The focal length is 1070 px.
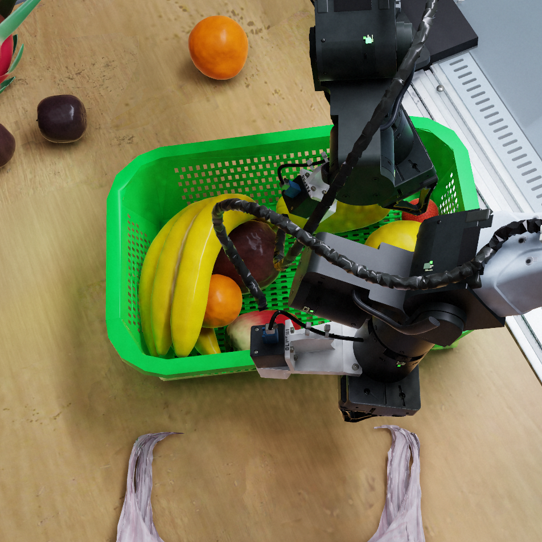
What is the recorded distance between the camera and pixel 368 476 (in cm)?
104.2

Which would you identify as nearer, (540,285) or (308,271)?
(540,285)

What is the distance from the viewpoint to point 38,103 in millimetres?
1262

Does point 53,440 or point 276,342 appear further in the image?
point 53,440

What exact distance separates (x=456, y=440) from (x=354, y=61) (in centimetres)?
39.2

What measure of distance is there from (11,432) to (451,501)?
1.484ft

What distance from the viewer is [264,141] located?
1.126 m

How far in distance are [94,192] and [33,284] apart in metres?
0.132

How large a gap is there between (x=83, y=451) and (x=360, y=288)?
0.422m

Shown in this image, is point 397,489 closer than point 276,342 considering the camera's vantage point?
No

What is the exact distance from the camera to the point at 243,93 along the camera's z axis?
1.291 meters

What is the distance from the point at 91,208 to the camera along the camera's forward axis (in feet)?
4.057

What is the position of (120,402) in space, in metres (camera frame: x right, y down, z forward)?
(-0.156, 0.137, 1.112)

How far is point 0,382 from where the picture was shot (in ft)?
3.742

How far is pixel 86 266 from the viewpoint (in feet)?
3.932

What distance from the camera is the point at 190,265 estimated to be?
103.5 centimetres

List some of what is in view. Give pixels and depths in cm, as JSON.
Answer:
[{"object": "orange fruit", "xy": [225, 50], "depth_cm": 125.1}, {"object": "red dragon fruit", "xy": [3, 39], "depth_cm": 126.7}, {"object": "crumpled pale purple sheet", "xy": [402, 534], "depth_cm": 99.9}, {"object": "green plastic basket", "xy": [146, 206], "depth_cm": 116.9}]

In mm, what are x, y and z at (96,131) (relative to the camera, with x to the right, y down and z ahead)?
(-210, -168, 1290)
